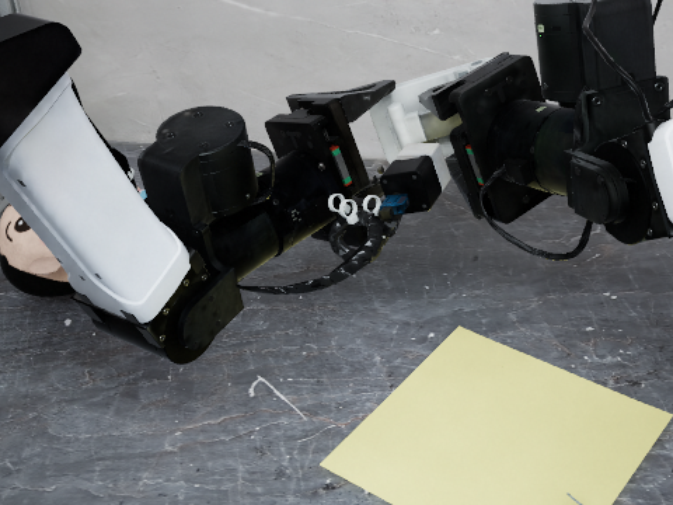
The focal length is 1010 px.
[request] What's the z-distance of the surface at (484, 380) from the camera? No need to be exact. Say it as you would aloud.
[reply] thirty-three inches
[request] Let me know whether the surface at (523, 11) is farther from the camera than 20 inches.
[reply] yes
[request] Is the surface at (321, 462) more than 20 inches from where the picture was taken?
[reply] yes
[request] Relative to the camera, is the surface at (232, 173) nearer than the surface at (153, 415)?
[reply] yes
[request] depth of the surface at (440, 180)
No need to be exact. Say it as you would aloud.
[reply] twenty-seven inches
[request] In three-dimensional space, how far apart are the surface at (4, 204) and the surface at (321, 462)? No need to be exact. Say it as you would aloud.
[reply] twenty-two inches
[request] How far from the camera would you say the surface at (4, 204) is? No need to be exact. Say it as you would aloud.
[reply] forty-five inches
